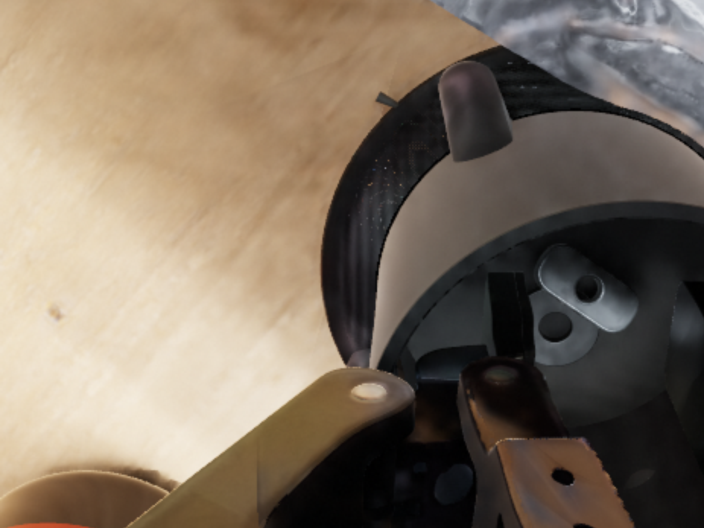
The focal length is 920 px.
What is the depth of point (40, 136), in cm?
19.9
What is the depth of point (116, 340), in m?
0.217
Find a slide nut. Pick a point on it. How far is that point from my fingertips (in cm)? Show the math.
Where the fingertips would meet: pixel (594, 327), depth: about 17.4 cm
Slide nut: pixel (605, 303), depth: about 19.6 cm
Forward = object depth - fingertip depth = 19.6 - 17.4 = 2.2 cm
Right of the fingertips: about 0.7 cm
Down from the fingertips: about -0.4 cm
Straight-line distance = sqrt(forward^2 + right^2 + down^2) = sqrt(2.2^2 + 0.7^2 + (-0.4)^2) = 2.3 cm
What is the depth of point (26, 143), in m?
0.200
